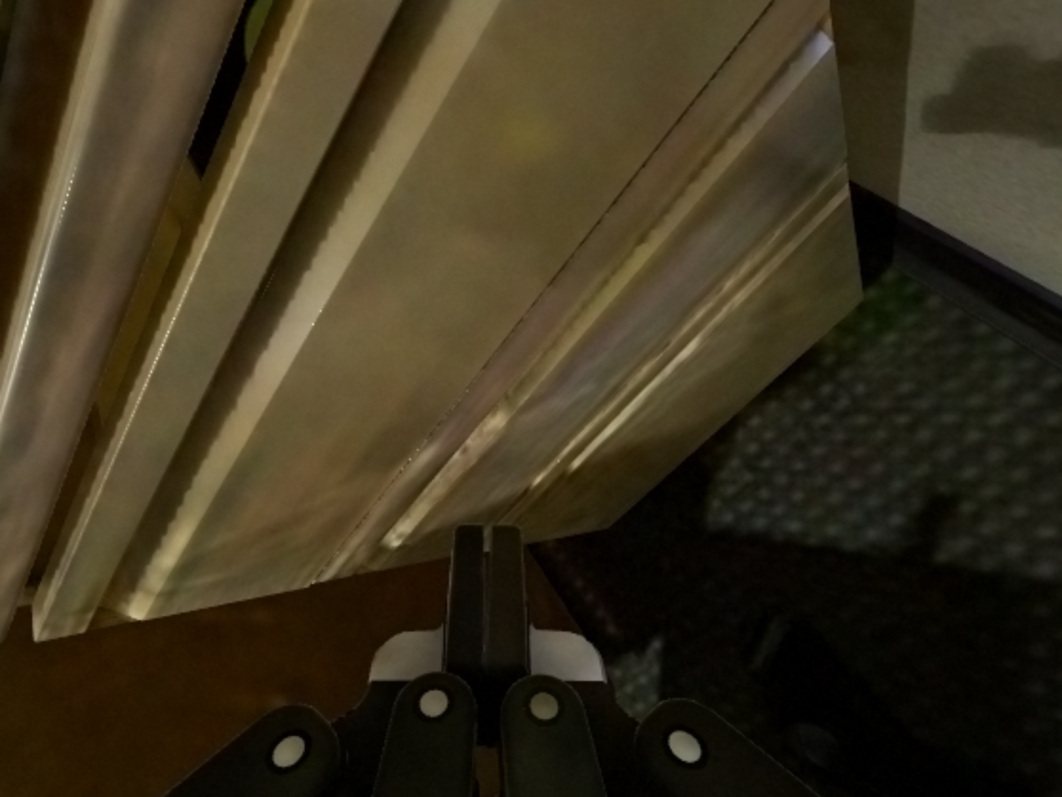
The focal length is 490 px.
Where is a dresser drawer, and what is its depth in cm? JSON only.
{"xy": [686, 210], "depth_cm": 23.8}
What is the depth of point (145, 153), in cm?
11.3
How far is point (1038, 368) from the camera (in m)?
0.49
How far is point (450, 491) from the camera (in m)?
0.33
